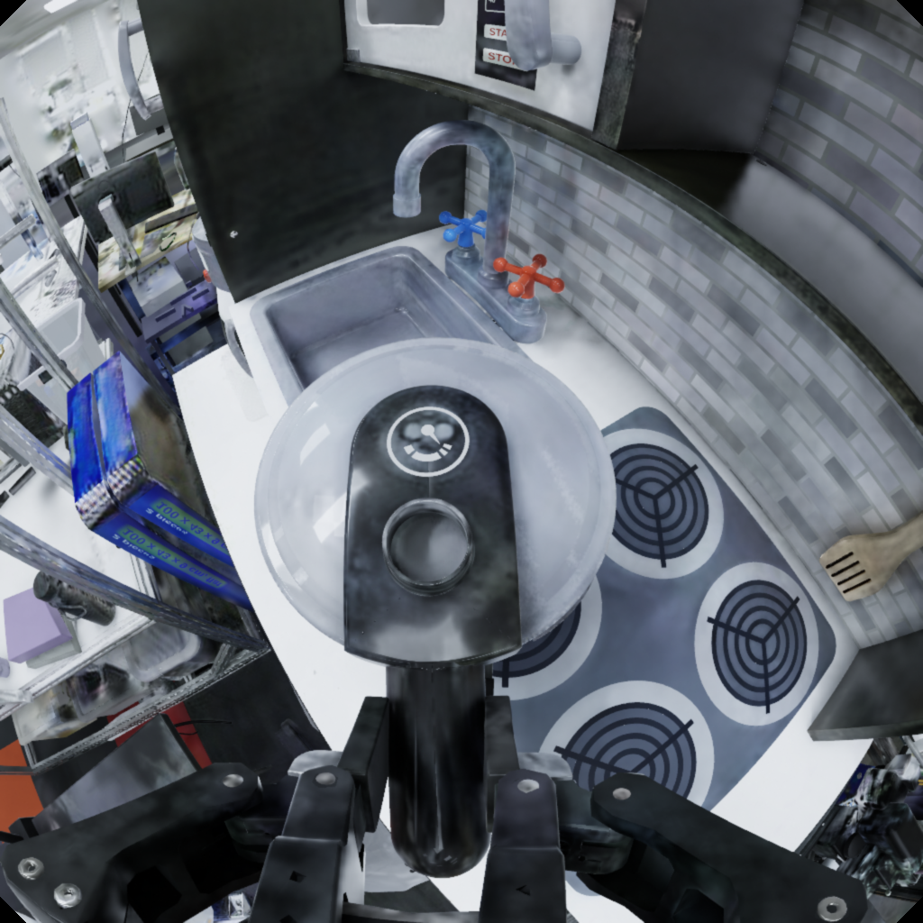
Need the left-right offset of the wooden spatula at [882, 562] wrt the fingertips. Use millimetres. Return JSON. Use signs: + is right.
Answer: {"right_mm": 275}
Checking: how far is the wooden spatula at [882, 562] from my camera right now, in millimetres? Return JSON.
Answer: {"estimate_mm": 181}
